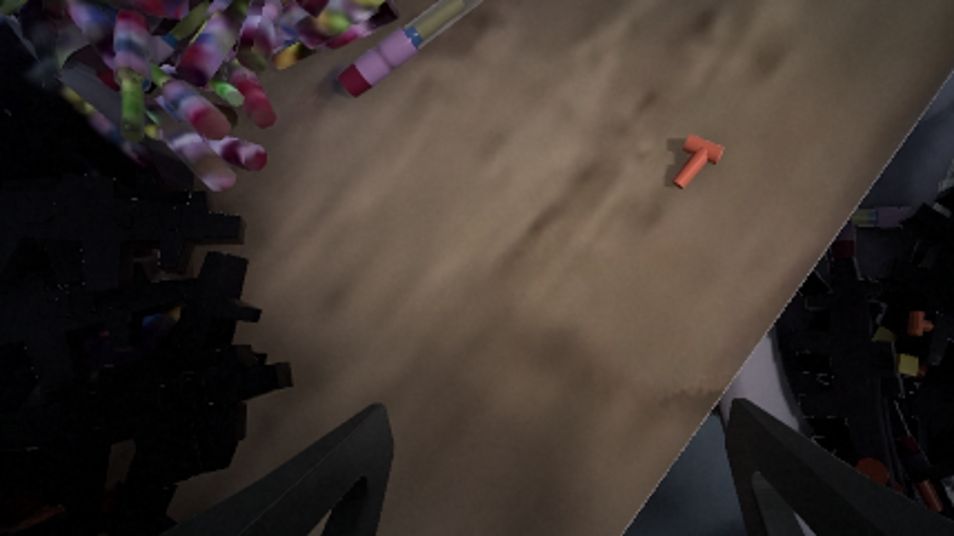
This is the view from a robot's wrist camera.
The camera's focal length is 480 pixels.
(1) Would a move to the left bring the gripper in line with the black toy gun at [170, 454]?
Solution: yes
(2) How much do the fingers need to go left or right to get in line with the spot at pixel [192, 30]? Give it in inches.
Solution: 6.4 inches to the left
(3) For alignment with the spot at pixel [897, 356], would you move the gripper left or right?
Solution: right
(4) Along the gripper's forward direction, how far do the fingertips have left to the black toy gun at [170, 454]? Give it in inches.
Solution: 1.0 inches
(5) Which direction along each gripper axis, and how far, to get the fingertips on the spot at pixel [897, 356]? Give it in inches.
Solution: 5.8 inches to the right, 1.9 inches down, 3.5 inches forward
